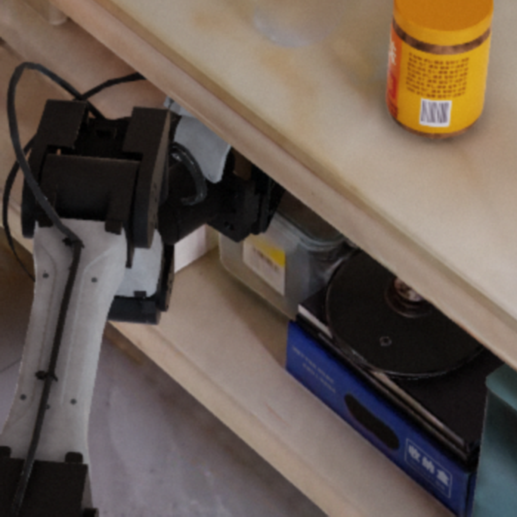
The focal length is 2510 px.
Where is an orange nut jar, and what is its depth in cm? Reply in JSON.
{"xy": [454, 89], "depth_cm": 190.7}
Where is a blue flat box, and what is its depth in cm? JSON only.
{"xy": [415, 445], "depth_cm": 212.6}
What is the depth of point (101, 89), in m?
2.153
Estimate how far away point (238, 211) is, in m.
2.132
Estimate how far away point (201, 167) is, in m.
2.123
